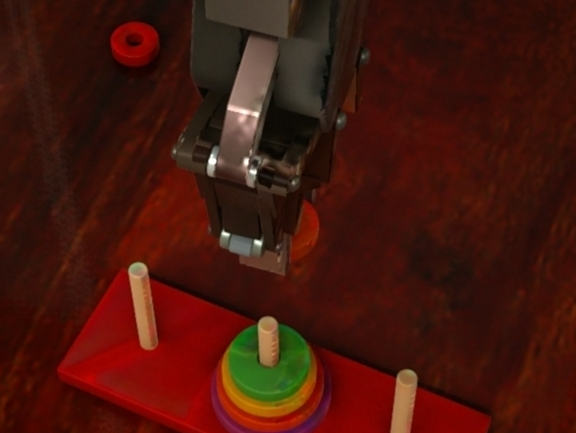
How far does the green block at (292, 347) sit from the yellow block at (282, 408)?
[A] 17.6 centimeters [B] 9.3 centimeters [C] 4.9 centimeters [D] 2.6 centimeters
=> [D] 2.6 centimeters
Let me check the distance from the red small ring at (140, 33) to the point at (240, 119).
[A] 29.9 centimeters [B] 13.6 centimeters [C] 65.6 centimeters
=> [A] 29.9 centimeters
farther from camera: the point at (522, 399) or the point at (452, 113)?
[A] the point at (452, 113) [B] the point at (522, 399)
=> [A] the point at (452, 113)
